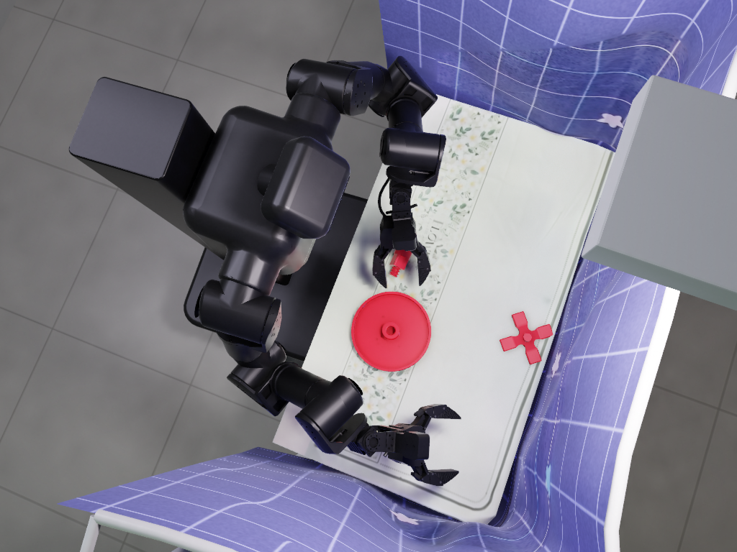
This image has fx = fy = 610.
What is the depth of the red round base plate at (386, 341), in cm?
151.0
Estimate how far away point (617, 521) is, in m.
0.65
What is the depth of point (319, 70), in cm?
114.4
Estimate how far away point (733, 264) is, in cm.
42.8
